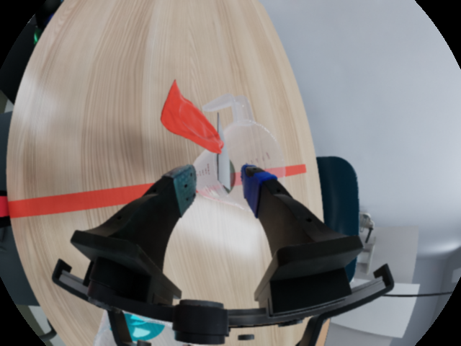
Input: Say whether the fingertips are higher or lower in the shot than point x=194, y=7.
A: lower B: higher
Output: A
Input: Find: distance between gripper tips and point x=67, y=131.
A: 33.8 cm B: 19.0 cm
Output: B
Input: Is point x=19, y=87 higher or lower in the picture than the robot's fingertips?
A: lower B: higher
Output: B
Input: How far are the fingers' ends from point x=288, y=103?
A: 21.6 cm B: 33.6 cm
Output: B
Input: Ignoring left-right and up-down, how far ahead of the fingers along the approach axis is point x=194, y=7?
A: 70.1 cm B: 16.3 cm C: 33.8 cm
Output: C
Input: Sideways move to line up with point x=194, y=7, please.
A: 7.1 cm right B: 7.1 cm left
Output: B
